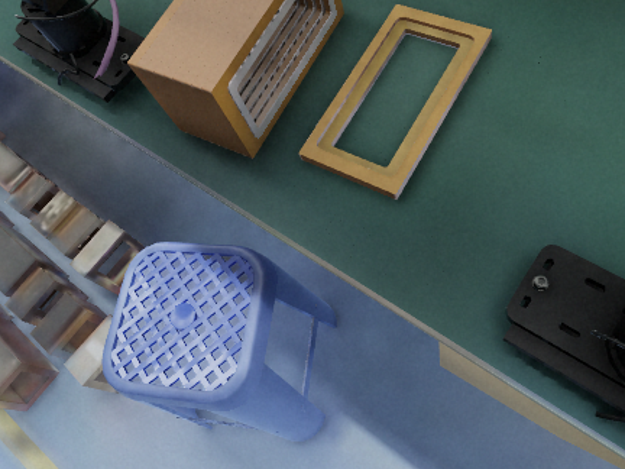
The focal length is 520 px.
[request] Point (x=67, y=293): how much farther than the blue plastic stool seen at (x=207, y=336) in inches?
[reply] ~18 inches.
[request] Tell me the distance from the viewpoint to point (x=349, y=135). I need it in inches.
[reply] ~21 inches.
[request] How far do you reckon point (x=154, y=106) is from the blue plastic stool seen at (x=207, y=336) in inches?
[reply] ~15 inches.
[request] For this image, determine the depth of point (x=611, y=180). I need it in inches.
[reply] ~17 inches.
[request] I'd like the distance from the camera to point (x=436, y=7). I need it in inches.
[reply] ~22 inches.
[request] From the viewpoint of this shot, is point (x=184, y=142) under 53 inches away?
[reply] Yes.
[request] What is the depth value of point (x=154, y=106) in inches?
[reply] ~23 inches.
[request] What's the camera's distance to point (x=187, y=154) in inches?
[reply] ~22 inches.
